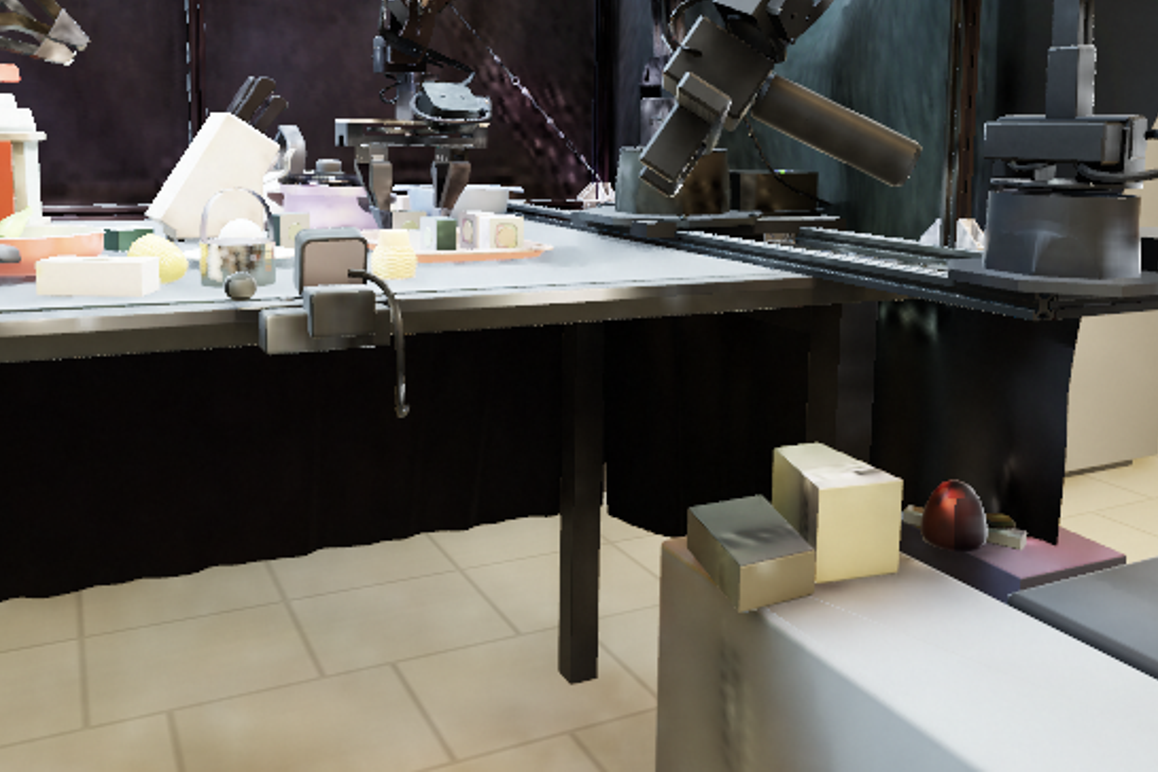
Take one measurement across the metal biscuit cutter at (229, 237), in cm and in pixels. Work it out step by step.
True size ≈ 5.5 cm
Edge pixels: (199, 237), (273, 237)
Size in pixels = 273 − 199 = 74 px
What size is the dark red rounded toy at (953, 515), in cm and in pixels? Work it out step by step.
True size ≈ 6.5 cm
Edge pixels: (953, 479), (953, 550)
Size in pixels = 550 − 479 = 71 px
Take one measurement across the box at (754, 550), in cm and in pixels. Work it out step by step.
True size ≈ 9.4 cm
Edge pixels: (699, 564), (802, 538)
Size in pixels = √((802 − 699)² + (564 − 538)²) = 106 px
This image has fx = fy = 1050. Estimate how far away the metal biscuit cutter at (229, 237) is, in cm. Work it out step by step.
Distance = focal length × true size / size in pixels = 1050 × 5.5 / 74 = 78.0 cm
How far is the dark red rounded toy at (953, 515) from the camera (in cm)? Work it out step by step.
Distance = focal length × true size / size in pixels = 1050 × 6.5 / 71 = 96.1 cm
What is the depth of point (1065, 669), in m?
0.754
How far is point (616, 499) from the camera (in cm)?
171.9
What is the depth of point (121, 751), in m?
1.493
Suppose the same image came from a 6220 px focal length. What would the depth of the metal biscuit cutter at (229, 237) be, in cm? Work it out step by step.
Distance = focal length × true size / size in pixels = 6220 × 5.5 / 74 = 462.3 cm
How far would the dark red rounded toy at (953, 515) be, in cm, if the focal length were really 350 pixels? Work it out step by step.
Distance = focal length × true size / size in pixels = 350 × 6.5 / 71 = 32.0 cm
